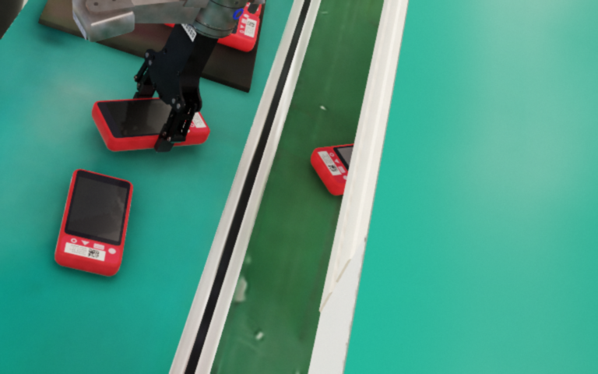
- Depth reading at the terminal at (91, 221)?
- 106.0 cm.
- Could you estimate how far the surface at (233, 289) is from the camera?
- 108.1 cm.
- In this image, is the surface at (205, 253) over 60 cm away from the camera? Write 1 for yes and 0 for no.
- 1
